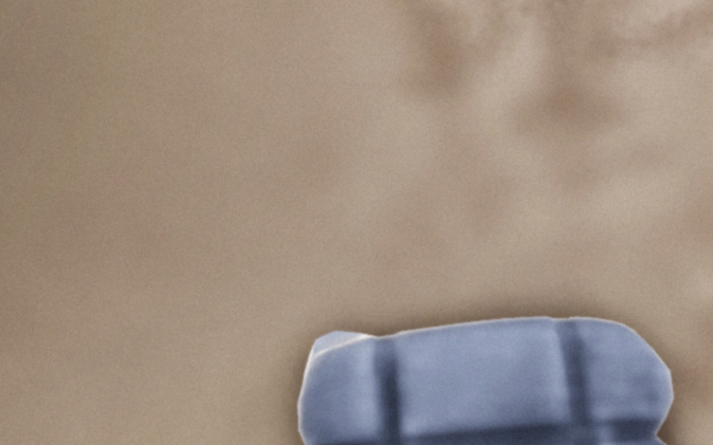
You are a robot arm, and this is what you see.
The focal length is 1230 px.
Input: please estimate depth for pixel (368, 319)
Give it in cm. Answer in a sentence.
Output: Pixel (368, 319) appears at a camera distance of 17.9 centimeters.
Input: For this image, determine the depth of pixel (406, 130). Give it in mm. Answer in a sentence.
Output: Along the camera's viewing axis, pixel (406, 130) is 190 millimeters out.
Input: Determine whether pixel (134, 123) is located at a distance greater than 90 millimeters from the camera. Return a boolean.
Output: True
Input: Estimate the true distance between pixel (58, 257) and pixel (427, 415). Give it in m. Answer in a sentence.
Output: The straight-line distance between pixel (58, 257) and pixel (427, 415) is 0.063 meters.
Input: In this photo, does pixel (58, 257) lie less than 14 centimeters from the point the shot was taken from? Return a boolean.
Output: False
